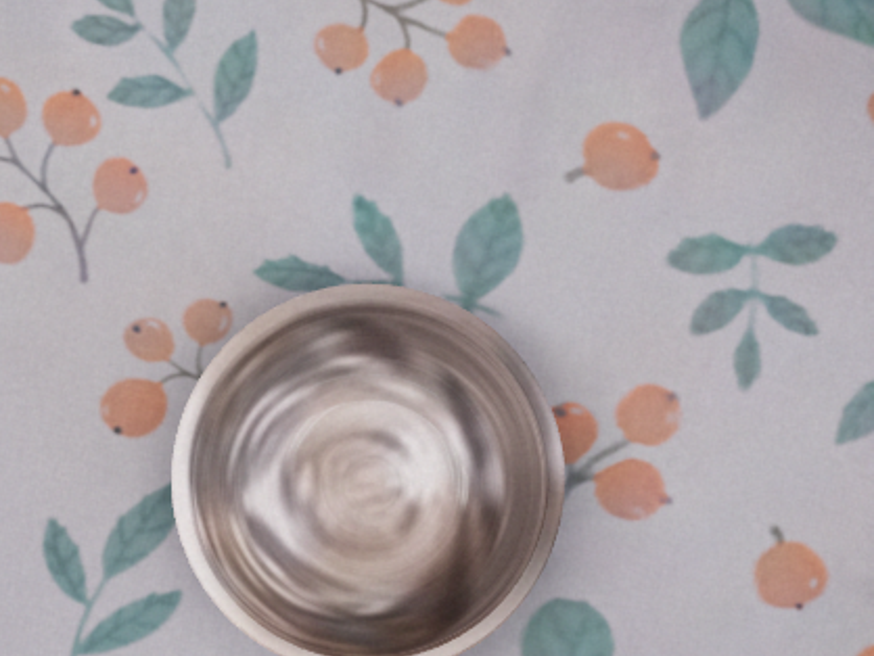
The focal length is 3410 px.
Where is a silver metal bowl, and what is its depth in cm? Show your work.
Position in the image: (446, 471)
Endpoints: (171, 480), (564, 480)
Size in pixels = 564 - 171 = 393 px
Actual size ≈ 13.1 cm
Distance = focal length · actual size / size in pixels = 3410 · 13.1 / 393 = 113.7 cm
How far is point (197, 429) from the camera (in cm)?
114.3
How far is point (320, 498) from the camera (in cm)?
118.6
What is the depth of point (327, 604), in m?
1.17
